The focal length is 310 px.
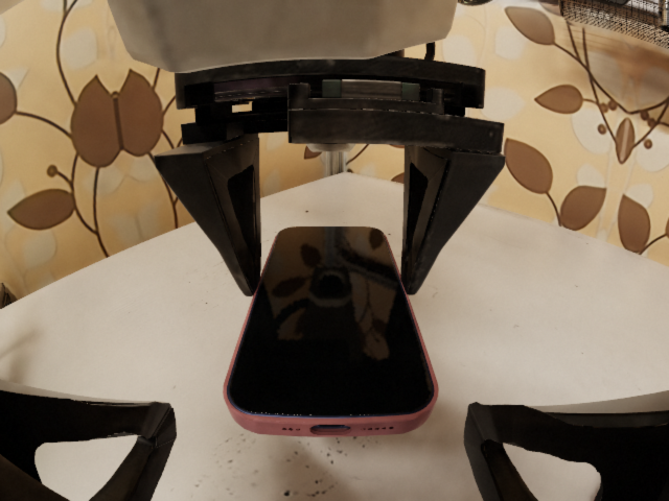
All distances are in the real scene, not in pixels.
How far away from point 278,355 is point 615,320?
0.319 meters

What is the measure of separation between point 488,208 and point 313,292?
441 mm

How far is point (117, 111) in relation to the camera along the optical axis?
1.133ft

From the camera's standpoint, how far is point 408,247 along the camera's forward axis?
0.146 metres

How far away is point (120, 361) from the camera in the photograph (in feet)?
0.632

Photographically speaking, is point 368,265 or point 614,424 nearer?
point 614,424

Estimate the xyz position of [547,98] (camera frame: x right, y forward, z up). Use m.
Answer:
(0.351, 0.384, 0.251)

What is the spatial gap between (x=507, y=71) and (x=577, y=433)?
0.564 metres

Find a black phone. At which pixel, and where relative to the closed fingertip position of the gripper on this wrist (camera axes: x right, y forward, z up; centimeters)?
[304,343], offset (-0.6, 3.2, 2.0)

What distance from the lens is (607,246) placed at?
352 millimetres

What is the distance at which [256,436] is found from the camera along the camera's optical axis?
152 millimetres

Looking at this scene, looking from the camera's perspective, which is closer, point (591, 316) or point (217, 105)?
point (217, 105)

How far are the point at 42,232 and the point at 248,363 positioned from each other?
1.463 ft

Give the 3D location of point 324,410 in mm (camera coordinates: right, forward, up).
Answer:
(-3, 88, -50)

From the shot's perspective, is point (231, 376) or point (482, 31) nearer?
point (231, 376)

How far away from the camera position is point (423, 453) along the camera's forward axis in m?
0.141

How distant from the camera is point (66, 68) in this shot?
258mm

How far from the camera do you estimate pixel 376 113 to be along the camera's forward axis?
3.29 inches
